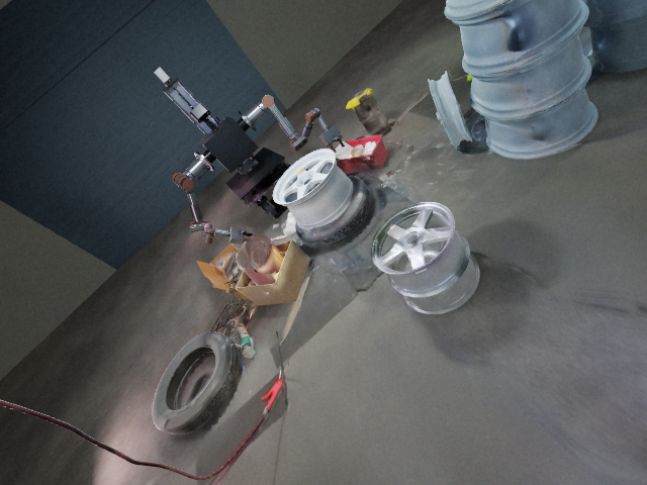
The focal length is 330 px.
Prompt: From the camera, how far is the grey-brown yellow-rimmed cylinder at column 365, row 105?
(1) 10.5 meters (2) 6.5 meters (3) 4.1 meters (4) 2.5 meters
Response: 4

Prompt: I'd like to know how much farther the black tyre at column 181, row 422 is than the point at column 421, row 258 from where the camera is.
(1) 0.9 meters (2) 0.5 meters
Response: 2

Prompt: What is the distance between the camera and the point at column 445, row 263?
(1) 1.3 meters (2) 2.7 meters
Response: 1

Prompt: Of the chrome wheel at column 436, row 224 and the point at column 160, row 392, which one is farther from the camera?
(1) the point at column 160, row 392 (2) the chrome wheel at column 436, row 224
Response: 1

Prompt: What's the distance between the point at column 597, row 31 and the chrome wheel at column 436, row 224?
(1) 0.6 meters (2) 0.3 meters (3) 1.4 meters
Response: 3

Prompt: The grey-brown yellow-rimmed cylinder at column 365, row 105 and the black tyre at column 181, row 422: distance?
(1) 1.4 meters (2) 3.9 meters (3) 2.4 meters
Response: 3

Prompt: Give me the difference in range between the point at column 237, row 157 and the point at column 547, row 55, the first being farther.
(1) 1.2 meters (2) 0.8 meters
Response: 1

